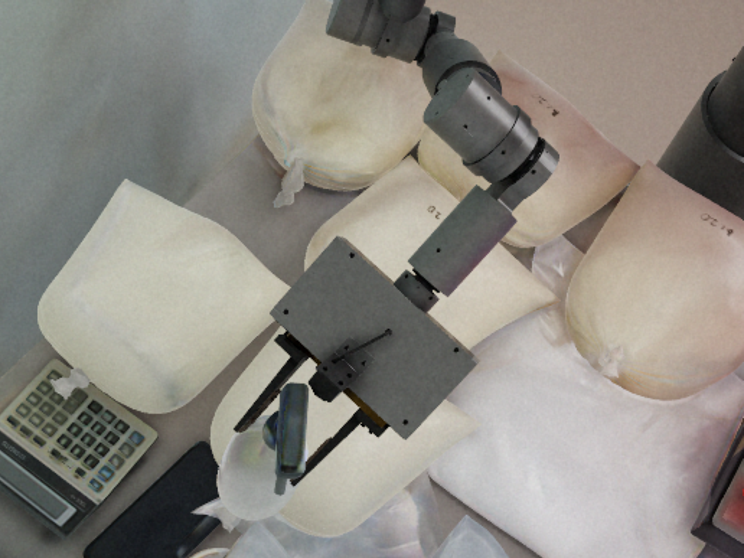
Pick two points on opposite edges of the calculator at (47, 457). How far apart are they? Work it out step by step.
Real size ≈ 15.4 cm
Opposite edges: (14, 501), (99, 390)
Size in the image = √((99 - 14)² + (501 - 390)²) = 140 px
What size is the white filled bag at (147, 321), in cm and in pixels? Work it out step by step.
Real size ≈ 21.8 cm
Opposite edges: (100, 389), (217, 223)
Size in the image = √((217 - 100)² + (389 - 223)²) = 203 px
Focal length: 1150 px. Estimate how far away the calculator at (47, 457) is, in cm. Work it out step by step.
Depth = focal length × real size / size in the image = 1150 × 15.4 / 140 = 126.5 cm
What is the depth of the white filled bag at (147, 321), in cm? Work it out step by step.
Depth = focal length × real size / size in the image = 1150 × 21.8 / 203 = 123.5 cm
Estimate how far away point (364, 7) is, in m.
1.157
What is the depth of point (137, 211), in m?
1.270
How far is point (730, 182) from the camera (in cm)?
146.3
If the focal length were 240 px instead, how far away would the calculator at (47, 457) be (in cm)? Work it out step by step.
Depth = focal length × real size / size in the image = 240 × 15.4 / 140 = 26.4 cm
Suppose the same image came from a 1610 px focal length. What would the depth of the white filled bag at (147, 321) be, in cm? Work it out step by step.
Depth = focal length × real size / size in the image = 1610 × 21.8 / 203 = 172.9 cm
